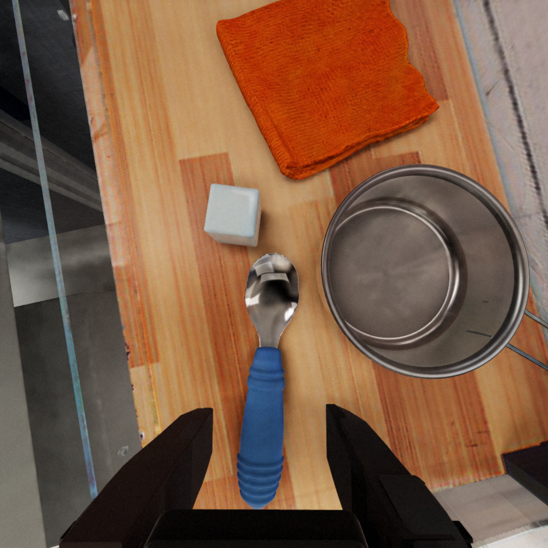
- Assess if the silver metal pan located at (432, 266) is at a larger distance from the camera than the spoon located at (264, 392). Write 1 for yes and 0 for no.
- 1
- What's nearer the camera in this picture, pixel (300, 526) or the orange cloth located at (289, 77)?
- Pixel (300, 526).
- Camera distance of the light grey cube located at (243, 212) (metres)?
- 0.089 m.
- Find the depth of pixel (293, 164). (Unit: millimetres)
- 106 mm.
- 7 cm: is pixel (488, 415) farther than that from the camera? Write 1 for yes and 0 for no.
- 1
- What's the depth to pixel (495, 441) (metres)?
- 0.109 m.
